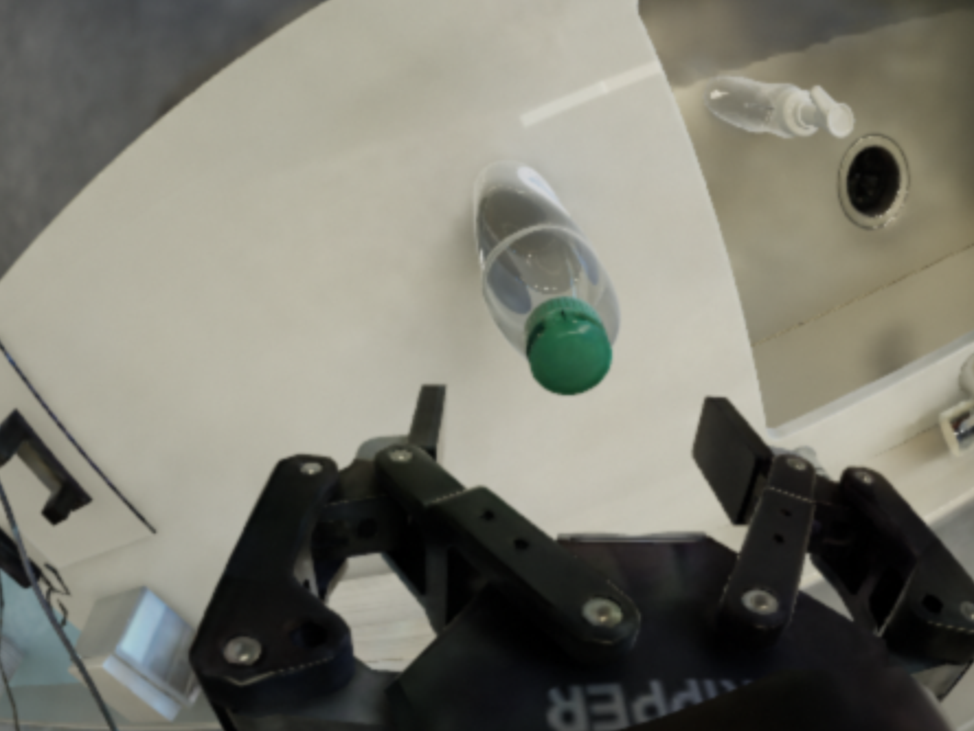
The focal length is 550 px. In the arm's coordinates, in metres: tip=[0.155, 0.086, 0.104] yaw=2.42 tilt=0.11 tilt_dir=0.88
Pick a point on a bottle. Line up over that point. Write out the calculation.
Bottle: at (516, 238)
Spot straight below the gripper: (563, 376)
Offset right in the picture ≈ -0.016 m
Offset up in the picture ≈ 0.034 m
Picture right, in the arm's axes = (cos(yaw), sin(yaw)) = (cos(2.42), sin(2.42)) = (-0.751, 0.661)
Picture up, in the arm's axes = (-sin(yaw), cos(yaw)) = (-0.661, -0.751)
Move = offset right · picture right + offset up · picture up = -0.016 · (-0.751, 0.661) + 0.034 · (-0.661, -0.751) = (-0.010, -0.036) m
Goal = tip + move = (0.155, 0.086) + (-0.010, -0.036) = (0.145, 0.050) m
Length of the move = √((-0.010)² + (-0.036)²) = 0.037 m
Lined up to begin with (within 0.02 m)? 0.037 ≥ 0.02, so no
